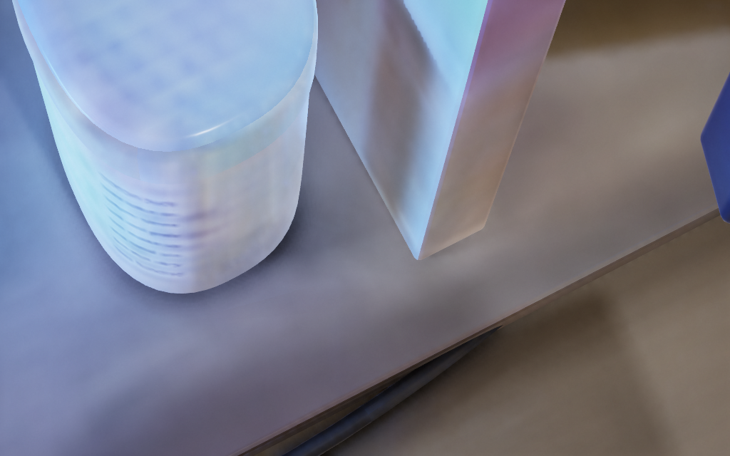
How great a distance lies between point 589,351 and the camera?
488 mm

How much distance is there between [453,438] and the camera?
18.92 inches

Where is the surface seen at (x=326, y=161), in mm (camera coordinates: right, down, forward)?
(-9, -15, 489)

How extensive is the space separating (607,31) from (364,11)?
100mm

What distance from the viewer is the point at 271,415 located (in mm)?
471

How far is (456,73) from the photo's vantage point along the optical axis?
37.7 cm

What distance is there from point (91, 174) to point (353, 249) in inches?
3.27

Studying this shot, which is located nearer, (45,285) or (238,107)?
(238,107)

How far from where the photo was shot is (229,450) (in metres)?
0.469

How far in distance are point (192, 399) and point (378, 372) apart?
0.042 metres

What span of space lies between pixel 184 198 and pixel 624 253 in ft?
0.401

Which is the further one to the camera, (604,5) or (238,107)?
(604,5)

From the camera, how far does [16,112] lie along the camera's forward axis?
1.599ft

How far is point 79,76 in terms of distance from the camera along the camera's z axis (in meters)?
0.385

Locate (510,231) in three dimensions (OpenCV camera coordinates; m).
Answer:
(0.033, 0.001, 0.486)

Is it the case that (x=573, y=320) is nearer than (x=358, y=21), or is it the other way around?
(x=358, y=21)

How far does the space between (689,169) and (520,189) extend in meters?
0.039

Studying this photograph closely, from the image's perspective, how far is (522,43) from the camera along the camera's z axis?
369mm

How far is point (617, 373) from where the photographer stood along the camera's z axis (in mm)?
487

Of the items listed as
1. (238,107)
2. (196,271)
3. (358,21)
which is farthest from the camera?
(196,271)

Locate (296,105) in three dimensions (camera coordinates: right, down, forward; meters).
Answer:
(-0.013, -0.023, 0.397)

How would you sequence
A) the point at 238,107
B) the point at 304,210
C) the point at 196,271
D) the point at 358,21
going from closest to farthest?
1. the point at 238,107
2. the point at 358,21
3. the point at 196,271
4. the point at 304,210
